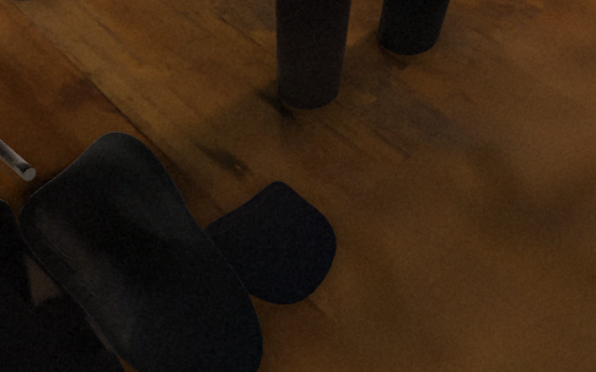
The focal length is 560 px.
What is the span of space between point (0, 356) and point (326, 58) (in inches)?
9.37

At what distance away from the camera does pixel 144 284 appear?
276mm

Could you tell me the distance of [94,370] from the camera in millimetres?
251

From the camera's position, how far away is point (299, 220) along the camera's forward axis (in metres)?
0.311

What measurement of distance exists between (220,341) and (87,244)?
3.61 inches

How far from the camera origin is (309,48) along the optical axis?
1.062 feet

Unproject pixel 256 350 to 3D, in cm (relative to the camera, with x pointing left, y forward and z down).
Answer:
(1.9, 26.8, 8.0)

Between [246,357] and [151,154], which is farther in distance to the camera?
[151,154]

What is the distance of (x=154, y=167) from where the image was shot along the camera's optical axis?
32.1 centimetres

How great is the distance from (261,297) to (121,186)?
0.101 m

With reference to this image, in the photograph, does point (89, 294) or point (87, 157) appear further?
point (87, 157)

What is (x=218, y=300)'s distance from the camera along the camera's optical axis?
275 millimetres

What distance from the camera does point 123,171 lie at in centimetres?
31.4

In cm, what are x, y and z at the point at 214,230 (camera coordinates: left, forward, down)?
(4.5, 30.7, 2.4)

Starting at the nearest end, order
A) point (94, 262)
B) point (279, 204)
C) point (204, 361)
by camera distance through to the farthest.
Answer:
point (204, 361) < point (94, 262) < point (279, 204)

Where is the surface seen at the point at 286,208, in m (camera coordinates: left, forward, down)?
(0.006, 0.316, 0.012)

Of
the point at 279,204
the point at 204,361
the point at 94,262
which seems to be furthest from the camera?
the point at 279,204

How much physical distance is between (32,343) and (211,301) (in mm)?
93

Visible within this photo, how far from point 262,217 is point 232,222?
0.016m

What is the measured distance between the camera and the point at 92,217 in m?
0.296

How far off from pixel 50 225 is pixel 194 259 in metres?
0.089

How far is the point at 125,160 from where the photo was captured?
0.319 meters
